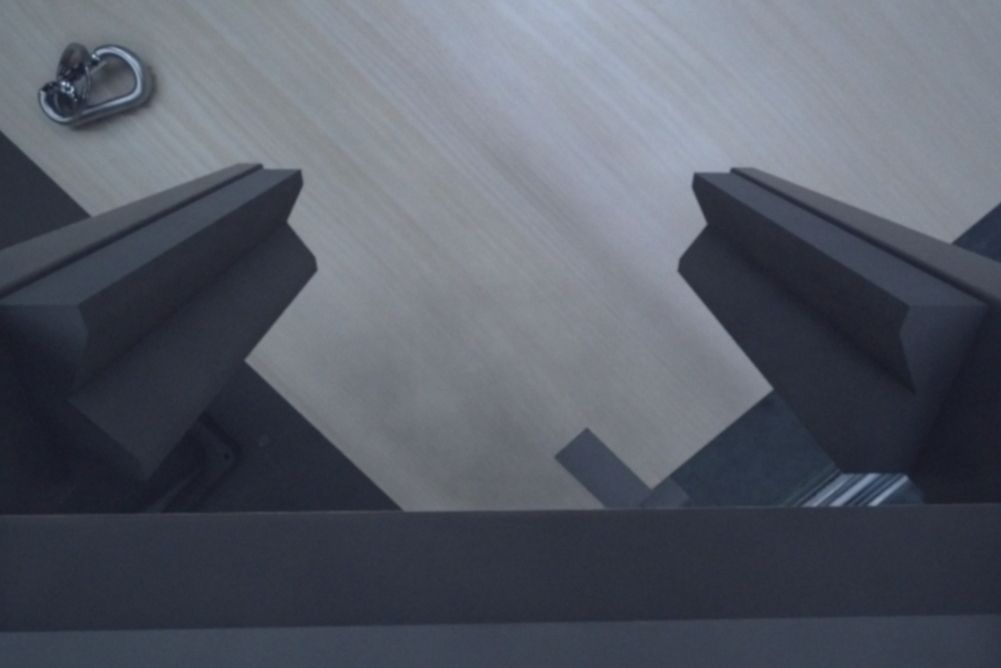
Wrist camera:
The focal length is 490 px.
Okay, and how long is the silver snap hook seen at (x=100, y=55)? Best guess, 0.047 m.
